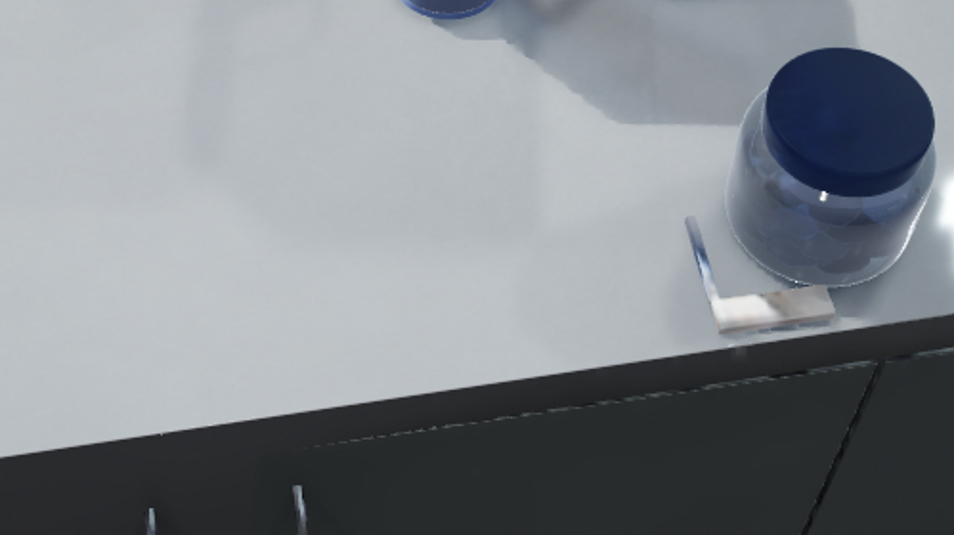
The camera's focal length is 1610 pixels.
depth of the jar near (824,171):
106.6 centimetres
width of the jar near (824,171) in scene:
13.7 centimetres
